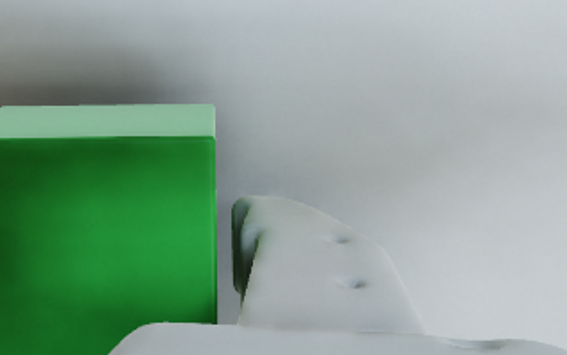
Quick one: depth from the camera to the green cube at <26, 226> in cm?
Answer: 6.9 cm
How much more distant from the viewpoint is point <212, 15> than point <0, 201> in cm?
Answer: 3.3 cm
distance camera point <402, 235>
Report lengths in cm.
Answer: 11.0 cm
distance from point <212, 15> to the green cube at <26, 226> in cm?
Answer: 4.3 cm
